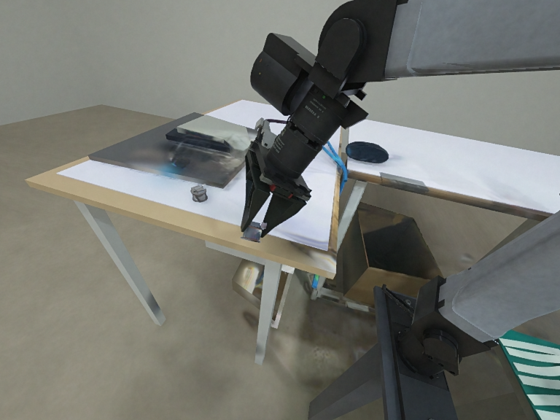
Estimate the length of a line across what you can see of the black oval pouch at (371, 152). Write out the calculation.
Actual size ~ 13.4 cm
Endpoints: (345, 148), (388, 155)
Size in pixels = sqrt((388 - 345)**2 + (155 - 148)**2) = 44 px
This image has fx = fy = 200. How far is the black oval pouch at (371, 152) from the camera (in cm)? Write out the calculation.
Distance = focal length * actual size / size in pixels = 200 * 13.4 / 44 = 60.9 cm
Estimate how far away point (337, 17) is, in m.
0.174
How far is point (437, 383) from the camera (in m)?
0.308
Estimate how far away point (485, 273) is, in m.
0.214
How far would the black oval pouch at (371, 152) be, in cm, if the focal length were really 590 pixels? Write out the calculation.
Distance = focal length * actual size / size in pixels = 590 * 13.4 / 44 = 179.7 cm
